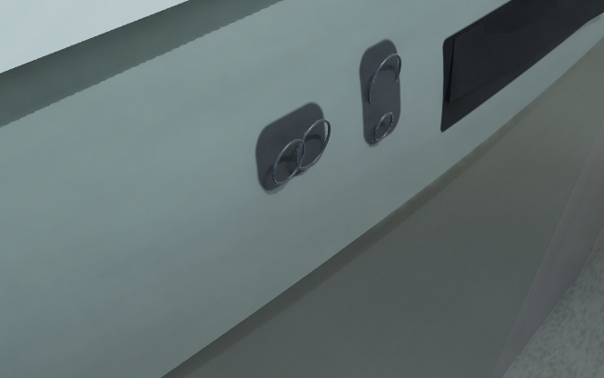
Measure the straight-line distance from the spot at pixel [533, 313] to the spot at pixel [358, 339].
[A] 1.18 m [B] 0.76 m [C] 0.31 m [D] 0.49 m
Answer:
[B]
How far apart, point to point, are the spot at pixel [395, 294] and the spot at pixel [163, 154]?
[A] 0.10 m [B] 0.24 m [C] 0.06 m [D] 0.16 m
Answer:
[B]
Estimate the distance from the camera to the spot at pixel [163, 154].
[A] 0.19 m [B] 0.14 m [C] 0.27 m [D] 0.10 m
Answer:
[A]
